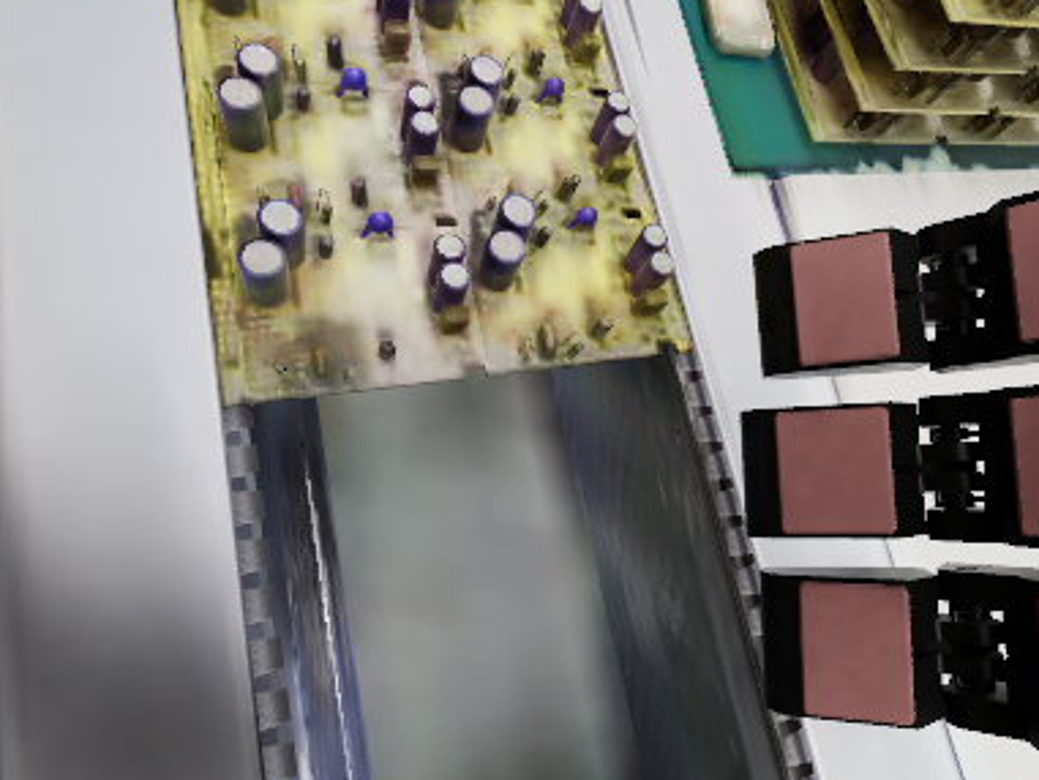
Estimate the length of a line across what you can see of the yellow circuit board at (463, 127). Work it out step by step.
Physical span ≈ 13.6 cm
Edge pixels: (193, 160), (629, 108)
Apparent span = √((629 − 193)² + (160 − 108)²) = 439 px
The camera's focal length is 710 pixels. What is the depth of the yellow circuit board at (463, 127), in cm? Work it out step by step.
Distance from the camera = focal length × physical span ÷ apparent span = 710 × 13.6 ÷ 439 = 22.0 cm
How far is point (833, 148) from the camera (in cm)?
29.1
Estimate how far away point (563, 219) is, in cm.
24.0
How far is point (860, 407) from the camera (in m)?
0.14
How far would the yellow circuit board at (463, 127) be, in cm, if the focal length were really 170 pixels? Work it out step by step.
Distance from the camera = focal length × physical span ÷ apparent span = 170 × 13.6 ÷ 439 = 5.3 cm
